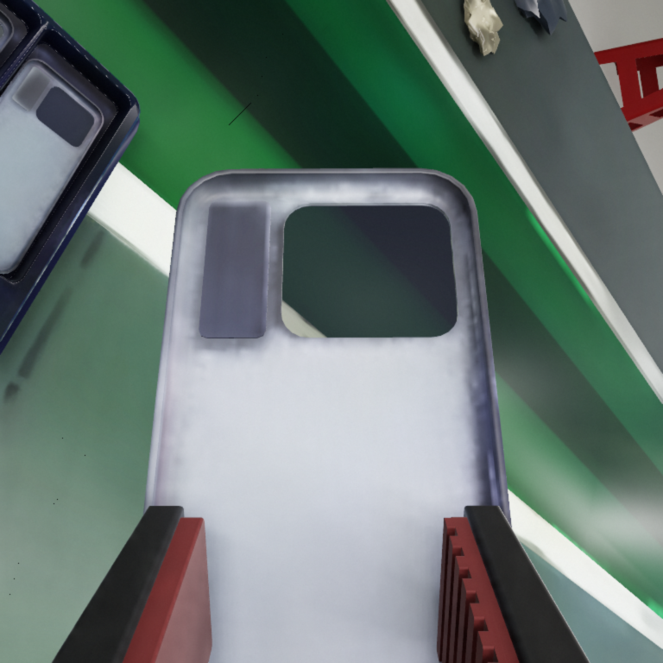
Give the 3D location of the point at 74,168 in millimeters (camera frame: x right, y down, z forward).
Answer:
(-159, -101, 401)

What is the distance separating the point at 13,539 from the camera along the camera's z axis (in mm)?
394

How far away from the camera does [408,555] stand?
0.098 meters

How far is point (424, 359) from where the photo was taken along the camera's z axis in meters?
0.111

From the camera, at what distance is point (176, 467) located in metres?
0.104

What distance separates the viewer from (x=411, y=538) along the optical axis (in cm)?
9.9

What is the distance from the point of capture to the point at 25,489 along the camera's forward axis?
0.402 meters

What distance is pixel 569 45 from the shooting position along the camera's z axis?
113.7 centimetres

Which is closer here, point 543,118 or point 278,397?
point 278,397

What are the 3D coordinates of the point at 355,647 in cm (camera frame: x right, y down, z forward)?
(0.3, 4.6, 9.3)

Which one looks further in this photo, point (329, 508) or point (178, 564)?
point (329, 508)

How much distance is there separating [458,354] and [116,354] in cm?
38.5

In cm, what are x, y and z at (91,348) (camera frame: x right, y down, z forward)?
(-16.4, 1.2, 44.2)

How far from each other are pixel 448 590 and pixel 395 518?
0.78 inches

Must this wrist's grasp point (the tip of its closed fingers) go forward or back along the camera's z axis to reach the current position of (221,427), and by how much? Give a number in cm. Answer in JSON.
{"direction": "forward", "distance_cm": 2.0}

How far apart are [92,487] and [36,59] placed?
27.3cm

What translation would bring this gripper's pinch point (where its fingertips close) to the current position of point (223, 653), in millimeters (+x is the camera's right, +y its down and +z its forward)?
(-15, 12, 6)

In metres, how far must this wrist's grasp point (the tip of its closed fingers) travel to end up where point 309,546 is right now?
0.013

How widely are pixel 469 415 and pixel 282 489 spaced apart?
0.108 ft

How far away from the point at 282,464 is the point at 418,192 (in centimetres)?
5.8

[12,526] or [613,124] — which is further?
[613,124]

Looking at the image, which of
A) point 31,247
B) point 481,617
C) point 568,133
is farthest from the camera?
point 568,133

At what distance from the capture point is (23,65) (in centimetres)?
38.4

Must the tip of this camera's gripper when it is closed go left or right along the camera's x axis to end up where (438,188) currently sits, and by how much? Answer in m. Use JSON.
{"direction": "right", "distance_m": 0.021}

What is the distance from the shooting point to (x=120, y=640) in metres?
0.063

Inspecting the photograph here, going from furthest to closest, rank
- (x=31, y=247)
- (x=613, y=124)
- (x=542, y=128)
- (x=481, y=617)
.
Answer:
(x=613, y=124), (x=542, y=128), (x=31, y=247), (x=481, y=617)

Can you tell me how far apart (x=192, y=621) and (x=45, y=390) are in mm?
378
